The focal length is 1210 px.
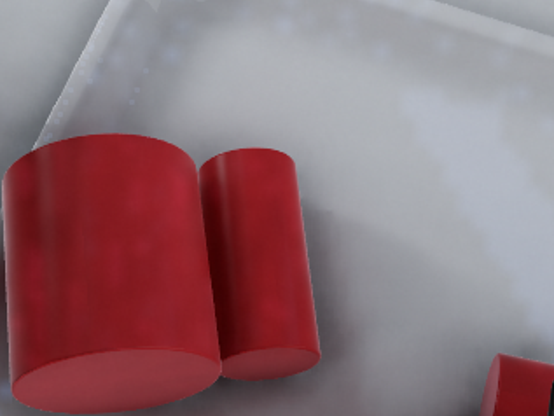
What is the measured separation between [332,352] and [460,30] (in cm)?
9.2

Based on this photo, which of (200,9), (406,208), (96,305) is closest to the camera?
(96,305)

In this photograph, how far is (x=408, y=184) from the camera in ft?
1.000

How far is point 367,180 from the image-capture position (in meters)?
0.305

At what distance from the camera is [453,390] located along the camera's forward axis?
0.283 m

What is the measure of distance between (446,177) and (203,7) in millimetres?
80

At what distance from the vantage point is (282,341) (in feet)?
0.858

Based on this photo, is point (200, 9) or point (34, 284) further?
point (200, 9)

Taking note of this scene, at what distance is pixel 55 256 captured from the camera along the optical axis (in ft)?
0.813

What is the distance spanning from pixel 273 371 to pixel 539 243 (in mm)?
74

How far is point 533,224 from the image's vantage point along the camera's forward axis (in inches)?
11.85

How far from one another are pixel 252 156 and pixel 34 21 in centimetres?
8.6

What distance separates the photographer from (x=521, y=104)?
0.315 metres

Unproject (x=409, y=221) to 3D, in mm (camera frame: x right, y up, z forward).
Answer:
(33, -3, 301)

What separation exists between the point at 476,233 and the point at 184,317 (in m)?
0.087

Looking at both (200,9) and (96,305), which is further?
(200,9)

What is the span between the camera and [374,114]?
31.3 cm

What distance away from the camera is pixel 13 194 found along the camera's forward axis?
262mm

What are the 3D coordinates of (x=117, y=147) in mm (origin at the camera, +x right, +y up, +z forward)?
(-34, 13, 257)

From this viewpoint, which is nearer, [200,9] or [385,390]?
[385,390]

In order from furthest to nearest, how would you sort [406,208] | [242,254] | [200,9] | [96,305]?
[200,9] > [406,208] > [242,254] > [96,305]

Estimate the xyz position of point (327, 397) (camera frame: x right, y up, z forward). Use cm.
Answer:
(1.2, -4.4, 28.1)
